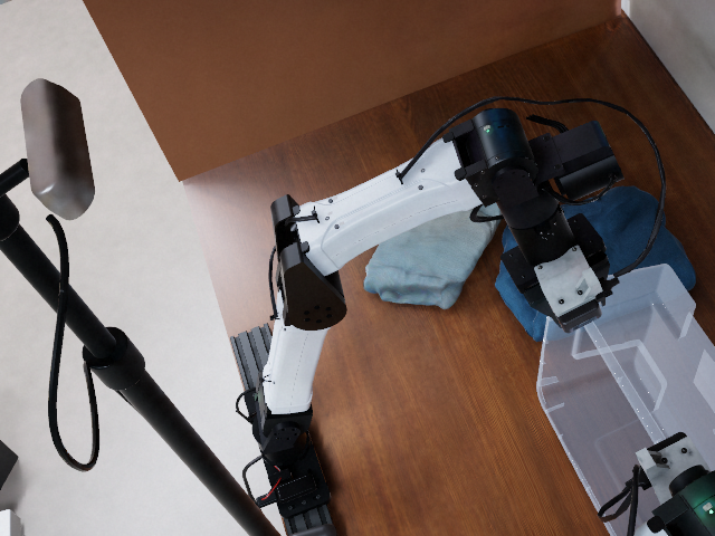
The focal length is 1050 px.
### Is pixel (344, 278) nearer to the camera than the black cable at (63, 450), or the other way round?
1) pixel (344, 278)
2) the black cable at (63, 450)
2) the black cable at (63, 450)

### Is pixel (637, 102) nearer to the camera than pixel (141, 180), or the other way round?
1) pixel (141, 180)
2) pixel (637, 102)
2) pixel (637, 102)

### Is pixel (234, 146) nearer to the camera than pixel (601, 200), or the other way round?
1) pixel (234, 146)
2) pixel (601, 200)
2) pixel (601, 200)

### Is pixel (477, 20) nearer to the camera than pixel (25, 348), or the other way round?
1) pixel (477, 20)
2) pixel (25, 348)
1) pixel (477, 20)

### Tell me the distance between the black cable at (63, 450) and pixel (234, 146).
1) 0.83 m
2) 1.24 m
2) 1.24 m

